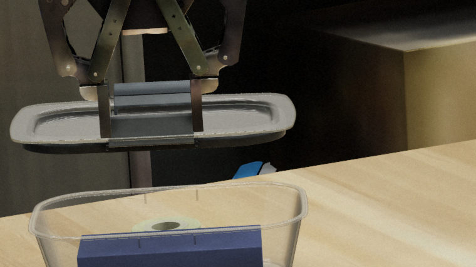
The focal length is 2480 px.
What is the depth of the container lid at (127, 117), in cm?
172.9
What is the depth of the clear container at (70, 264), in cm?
171.2
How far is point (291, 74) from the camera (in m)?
2.606
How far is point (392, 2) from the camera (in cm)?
268.0
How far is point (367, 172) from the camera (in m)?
2.058
